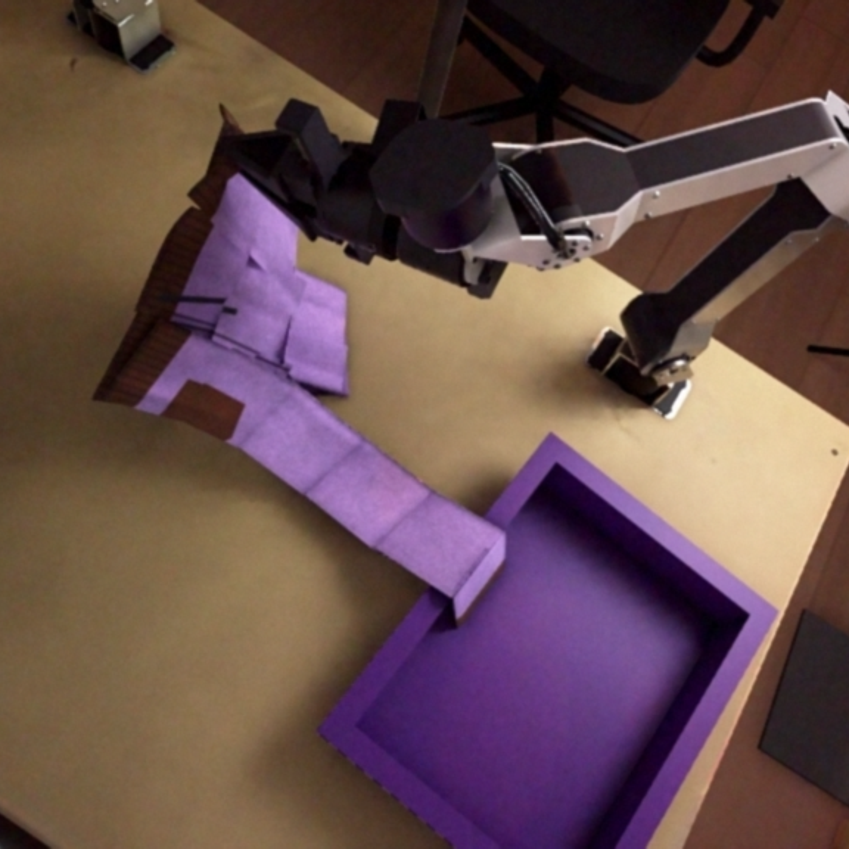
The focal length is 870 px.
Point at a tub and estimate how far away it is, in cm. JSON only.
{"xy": [602, 599], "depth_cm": 86.1}
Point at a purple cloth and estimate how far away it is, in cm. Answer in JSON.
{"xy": [227, 320], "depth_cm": 69.9}
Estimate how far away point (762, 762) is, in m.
1.629
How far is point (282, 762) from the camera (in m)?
0.753
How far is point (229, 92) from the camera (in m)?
0.990
